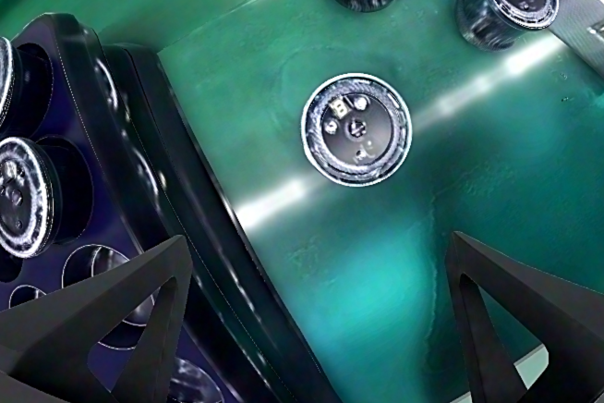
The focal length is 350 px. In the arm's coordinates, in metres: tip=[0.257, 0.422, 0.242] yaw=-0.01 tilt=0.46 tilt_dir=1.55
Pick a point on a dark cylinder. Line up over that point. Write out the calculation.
Dark cylinder: pixel (377, 141)
Spot straight below the gripper: (317, 194)
Gap right in the image ≈ 0.039 m
Gap up in the image ≈ 0.039 m
Image right, in the arm's axes = (cos(yaw), sin(yaw)) = (cos(-0.01), sin(-0.01)) = (1.000, -0.010)
Image up, in the arm's axes = (-sin(yaw), cos(yaw)) = (0.010, 1.000)
Move = gap right · image right + gap up · image up = 0.039 · (1.000, -0.010) + 0.039 · (0.010, 1.000) = (0.039, 0.039) m
New position = tip + move = (0.257, 0.422) + (0.039, 0.039) = (0.296, 0.461) m
Length of the move = √(0.039² + 0.039²) = 0.055 m
Lined up already (within 0.02 m)? 0.055 ≥ 0.02, so no
